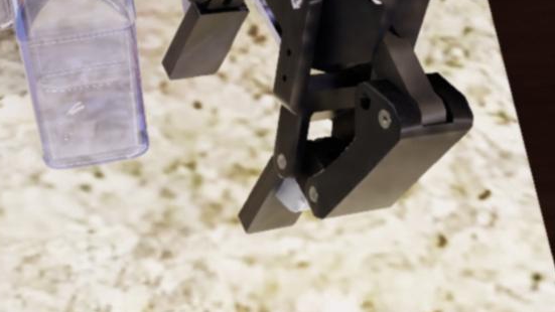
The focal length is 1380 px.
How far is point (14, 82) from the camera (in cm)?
80.1
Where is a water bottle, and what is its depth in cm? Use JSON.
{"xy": [71, 9], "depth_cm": 65.3}
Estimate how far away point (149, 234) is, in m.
0.736
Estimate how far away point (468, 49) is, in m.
0.798
